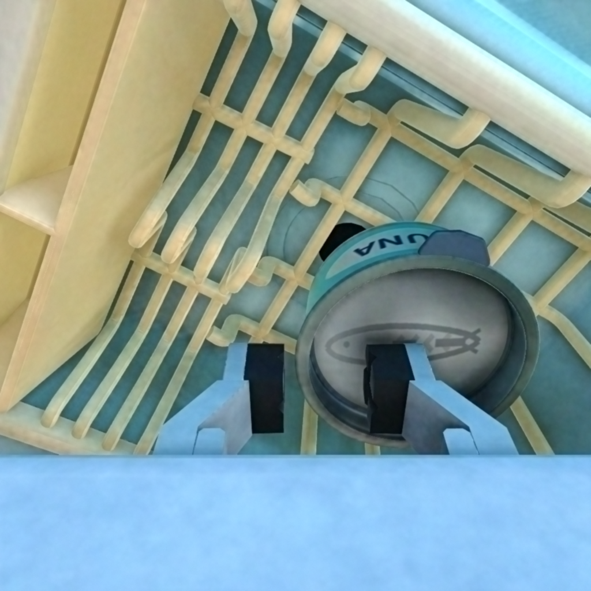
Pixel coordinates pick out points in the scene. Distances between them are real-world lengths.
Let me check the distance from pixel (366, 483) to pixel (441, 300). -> 7.2 cm
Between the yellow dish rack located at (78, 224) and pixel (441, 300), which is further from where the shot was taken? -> pixel (441, 300)
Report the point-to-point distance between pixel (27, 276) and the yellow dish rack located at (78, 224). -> 5.3 cm
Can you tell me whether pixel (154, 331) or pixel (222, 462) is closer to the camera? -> pixel (222, 462)
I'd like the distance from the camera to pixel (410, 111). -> 13.0 cm
